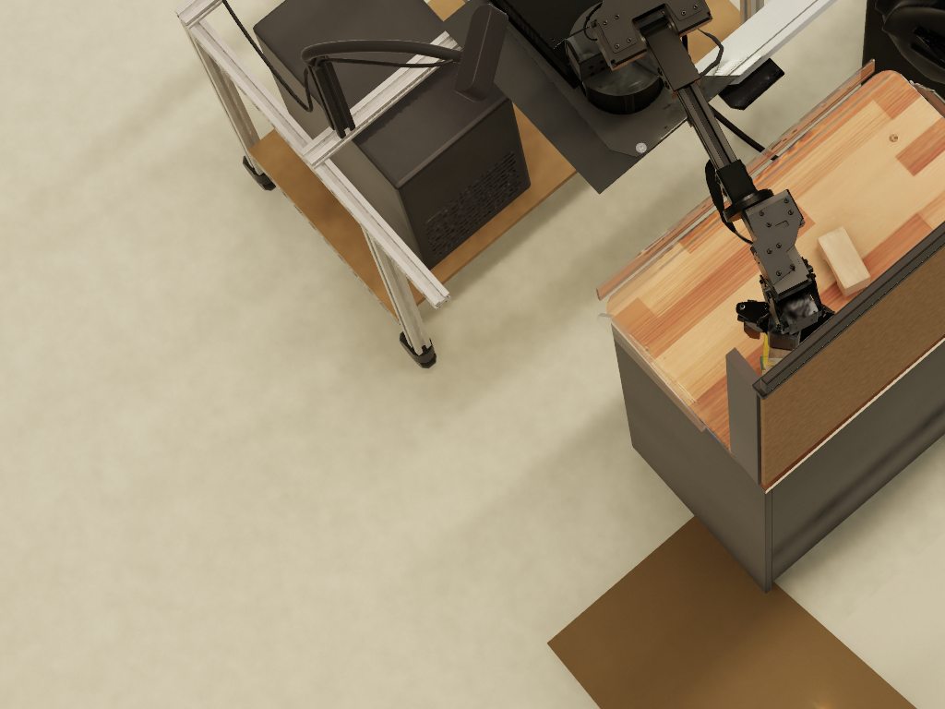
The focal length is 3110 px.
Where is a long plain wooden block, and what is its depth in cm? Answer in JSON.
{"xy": [837, 251], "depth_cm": 312.2}
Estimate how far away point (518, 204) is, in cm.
358.5
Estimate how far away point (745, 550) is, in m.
3.500
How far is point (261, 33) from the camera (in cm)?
334.7
